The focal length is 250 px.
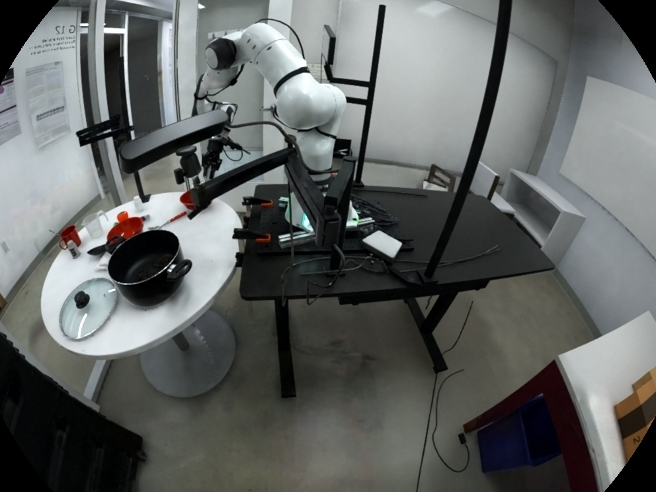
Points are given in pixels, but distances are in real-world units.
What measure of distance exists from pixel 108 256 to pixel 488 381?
1.998m

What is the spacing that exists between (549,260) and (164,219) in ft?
5.409

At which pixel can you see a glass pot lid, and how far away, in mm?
[84,317], 463 mm

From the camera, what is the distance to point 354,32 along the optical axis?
1496mm

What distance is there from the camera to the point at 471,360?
1.283 meters

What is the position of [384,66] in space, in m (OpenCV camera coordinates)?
(0.462, -1.475, 1.680)

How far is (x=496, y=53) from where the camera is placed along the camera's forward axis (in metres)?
0.296

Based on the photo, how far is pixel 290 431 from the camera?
36.95 inches

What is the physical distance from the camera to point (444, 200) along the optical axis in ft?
3.547

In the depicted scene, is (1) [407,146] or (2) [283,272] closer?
(2) [283,272]

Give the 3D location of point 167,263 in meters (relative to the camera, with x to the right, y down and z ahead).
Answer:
(-0.518, 0.055, 0.703)

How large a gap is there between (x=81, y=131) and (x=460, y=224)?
173.6 centimetres

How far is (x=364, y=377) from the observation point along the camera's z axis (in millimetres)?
1199

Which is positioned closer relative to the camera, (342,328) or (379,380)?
(379,380)

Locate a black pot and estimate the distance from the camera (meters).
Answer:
(133, 260), 0.669 meters

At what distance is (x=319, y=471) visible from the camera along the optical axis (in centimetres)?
79.2

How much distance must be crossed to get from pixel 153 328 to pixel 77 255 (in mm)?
599

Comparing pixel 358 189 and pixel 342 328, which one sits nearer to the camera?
pixel 358 189

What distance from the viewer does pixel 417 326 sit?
1.431 metres
